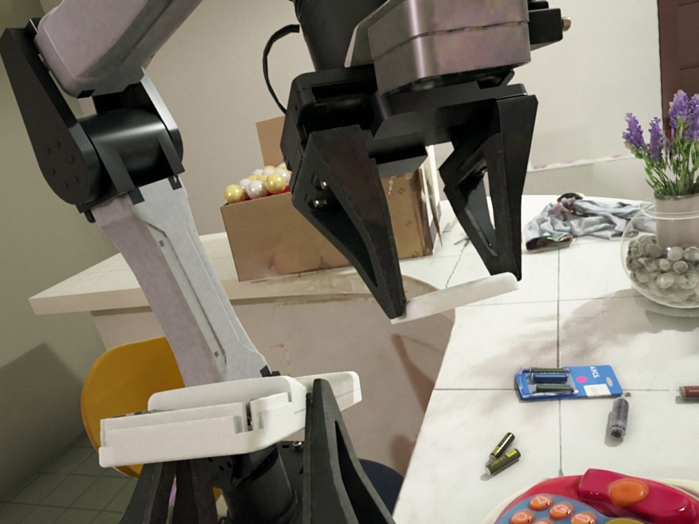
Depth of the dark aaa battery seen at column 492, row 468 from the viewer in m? ~0.556 metres.
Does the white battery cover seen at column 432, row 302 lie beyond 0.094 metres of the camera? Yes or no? Yes.
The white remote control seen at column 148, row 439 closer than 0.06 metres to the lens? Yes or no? No.
